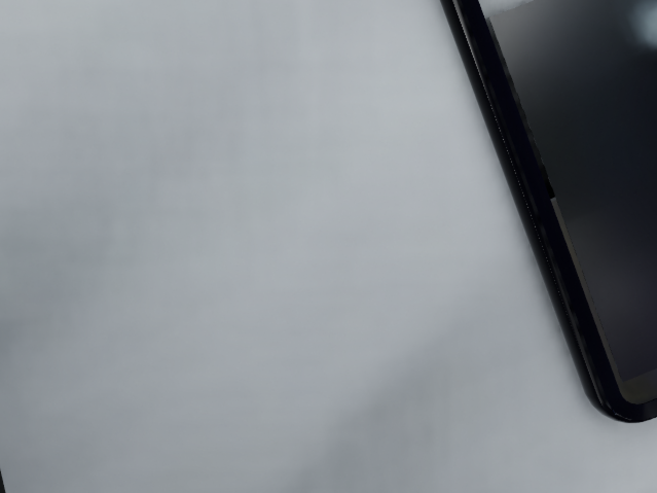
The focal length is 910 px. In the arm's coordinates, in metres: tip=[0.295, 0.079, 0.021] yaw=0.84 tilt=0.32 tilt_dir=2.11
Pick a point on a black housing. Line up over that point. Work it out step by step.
Black housing: pixel (567, 55)
Where the gripper would land: (309, 306)
Gap right in the picture ≈ 0.054 m
Gap up in the picture ≈ 0.052 m
Picture right, in the arm's axes = (cos(yaw), sin(yaw)) = (cos(0.84), sin(0.84)) = (0.667, 0.745)
Picture up, in the arm's axes = (-sin(yaw), cos(yaw)) = (-0.745, 0.667)
Move = gap right · picture right + gap up · picture up = 0.054 · (0.667, 0.745) + 0.052 · (-0.745, 0.667) = (-0.003, 0.075) m
Target = tip + move = (0.295, 0.079) + (-0.003, 0.075) = (0.292, 0.154) m
Distance to move = √((-0.003)² + 0.075²) = 0.075 m
Lined up before the move (within 0.02 m)? 0.075 ≥ 0.02, so no
